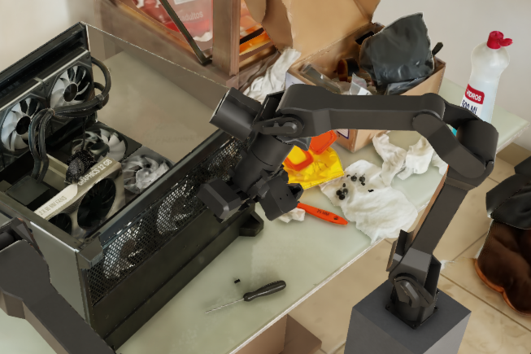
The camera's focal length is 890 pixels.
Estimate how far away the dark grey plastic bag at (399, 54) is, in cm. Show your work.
Actual size ≈ 13.9 cm
Edges: (368, 74), (429, 36)
Size in the image = sqrt((429 - 368)^2 + (74 - 36)^2) = 72 px
Distance from the camera = focal length * actual size / size in the image = 890 * 13.9 / 72 = 171.8 cm
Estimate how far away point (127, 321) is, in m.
1.452
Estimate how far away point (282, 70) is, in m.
1.795
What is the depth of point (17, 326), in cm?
151.4
